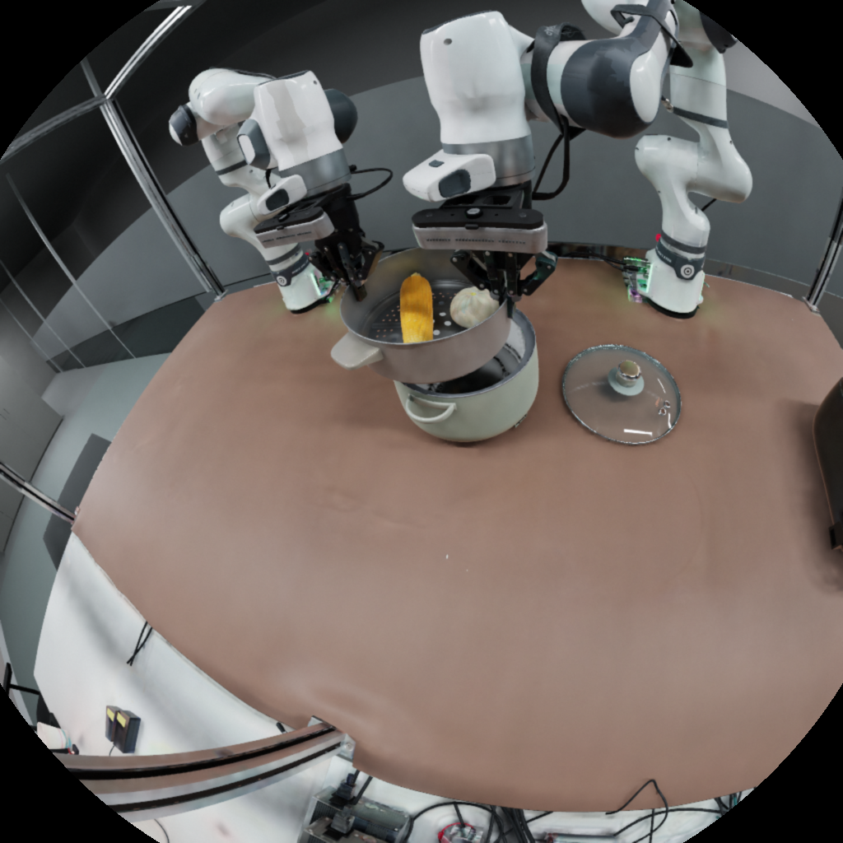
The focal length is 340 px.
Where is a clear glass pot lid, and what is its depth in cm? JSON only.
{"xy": [601, 374], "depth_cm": 55.4}
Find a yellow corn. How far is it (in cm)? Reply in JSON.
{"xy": [419, 309], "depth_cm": 46.4}
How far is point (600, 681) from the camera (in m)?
0.311
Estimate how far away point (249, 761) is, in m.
0.175
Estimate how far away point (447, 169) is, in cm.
23.9
